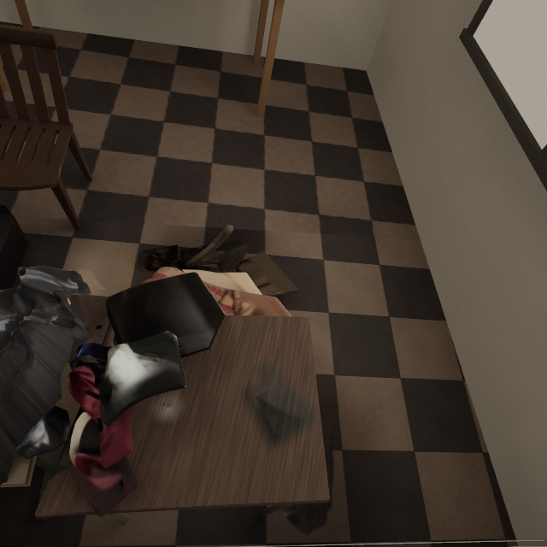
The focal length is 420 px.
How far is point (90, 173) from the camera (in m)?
2.395
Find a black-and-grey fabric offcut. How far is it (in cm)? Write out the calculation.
Position in the image: (50, 437)
Endpoints: (35, 425), (58, 446)
Span in the image = sqrt((58 - 35)**2 + (446 - 425)**2) = 31 px
Real span ~ 7.4 cm
Depth = focal length * real span / span in the image = 420 * 7.4 / 31 = 100.3 cm
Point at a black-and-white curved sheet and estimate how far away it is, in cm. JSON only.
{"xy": [161, 366], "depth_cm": 95.5}
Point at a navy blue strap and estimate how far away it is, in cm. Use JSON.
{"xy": [102, 355], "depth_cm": 107.5}
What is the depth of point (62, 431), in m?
0.957
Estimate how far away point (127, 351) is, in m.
0.973
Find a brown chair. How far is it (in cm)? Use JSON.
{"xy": [32, 179], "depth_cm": 182.2}
